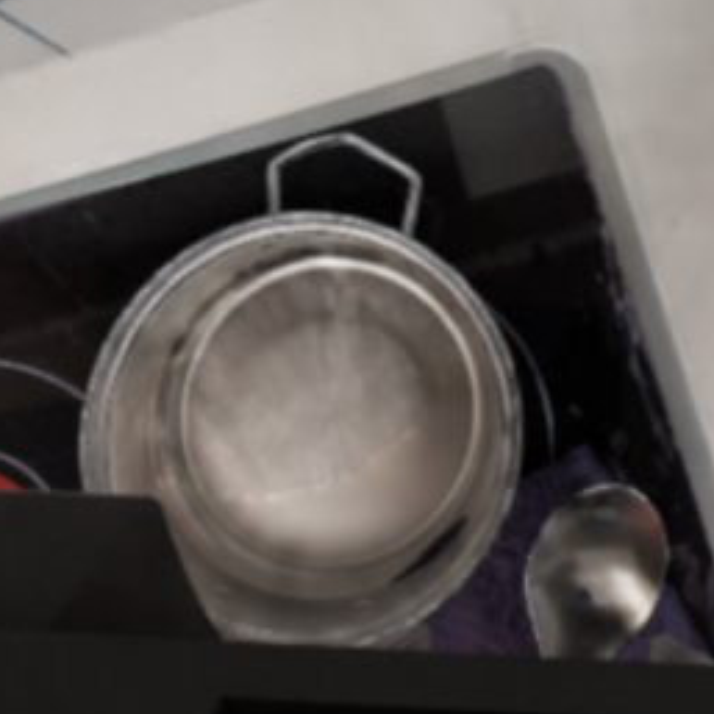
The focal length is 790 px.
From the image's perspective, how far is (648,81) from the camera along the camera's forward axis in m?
0.201

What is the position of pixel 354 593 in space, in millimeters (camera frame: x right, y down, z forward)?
(3, 56, 213)

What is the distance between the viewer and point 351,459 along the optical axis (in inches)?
8.56

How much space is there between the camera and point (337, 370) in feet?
0.713

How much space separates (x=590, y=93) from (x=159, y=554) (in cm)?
18.3

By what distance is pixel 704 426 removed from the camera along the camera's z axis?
203 millimetres

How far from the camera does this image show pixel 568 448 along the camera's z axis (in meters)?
0.207

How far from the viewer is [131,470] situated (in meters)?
0.212

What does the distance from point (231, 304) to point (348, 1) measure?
3.60 inches

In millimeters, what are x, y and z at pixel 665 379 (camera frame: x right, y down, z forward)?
(82, 6, 200)

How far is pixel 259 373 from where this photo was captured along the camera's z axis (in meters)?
0.222

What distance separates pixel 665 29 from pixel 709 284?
74mm

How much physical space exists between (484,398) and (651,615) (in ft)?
0.215

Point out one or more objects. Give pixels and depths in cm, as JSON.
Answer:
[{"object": "silver metal pot", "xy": [254, 357], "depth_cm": 22.2}]

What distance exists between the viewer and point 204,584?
0.209 metres
